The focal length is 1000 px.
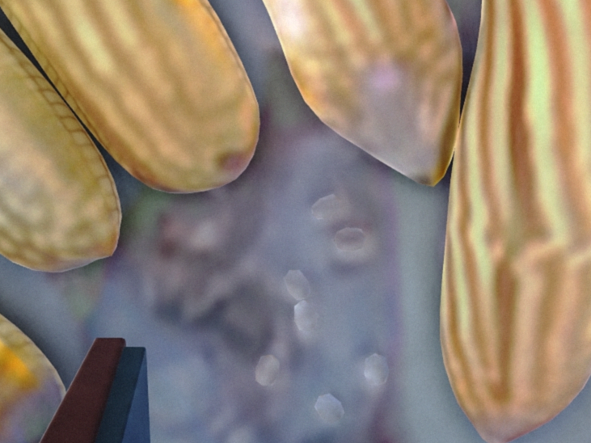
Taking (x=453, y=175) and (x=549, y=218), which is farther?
(x=453, y=175)

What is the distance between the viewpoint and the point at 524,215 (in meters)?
0.253

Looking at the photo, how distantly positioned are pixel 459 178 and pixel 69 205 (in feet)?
0.342

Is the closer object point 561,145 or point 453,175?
point 561,145

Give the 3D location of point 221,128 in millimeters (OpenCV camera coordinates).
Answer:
(-20, -25, 262)

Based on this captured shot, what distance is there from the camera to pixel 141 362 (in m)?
0.133

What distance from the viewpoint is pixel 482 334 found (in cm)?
26.0

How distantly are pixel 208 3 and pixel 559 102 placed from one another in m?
0.097

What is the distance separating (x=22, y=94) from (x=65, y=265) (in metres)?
0.048

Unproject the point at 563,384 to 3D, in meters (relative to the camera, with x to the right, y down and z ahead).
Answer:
(0.068, 0.041, 0.255)

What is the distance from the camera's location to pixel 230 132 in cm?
26.4

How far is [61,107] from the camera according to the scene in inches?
10.49

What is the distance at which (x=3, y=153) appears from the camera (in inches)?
9.97

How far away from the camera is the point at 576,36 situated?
24.8 centimetres

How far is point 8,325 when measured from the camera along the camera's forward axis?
27.0cm

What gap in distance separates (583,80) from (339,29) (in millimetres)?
62
